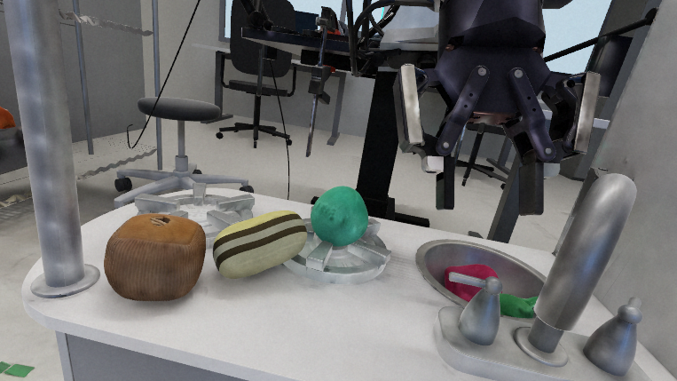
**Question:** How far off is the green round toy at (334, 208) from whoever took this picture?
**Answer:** about 337 millimetres

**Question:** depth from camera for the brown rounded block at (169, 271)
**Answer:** about 247 millimetres

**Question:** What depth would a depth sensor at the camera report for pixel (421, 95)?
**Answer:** about 239 millimetres

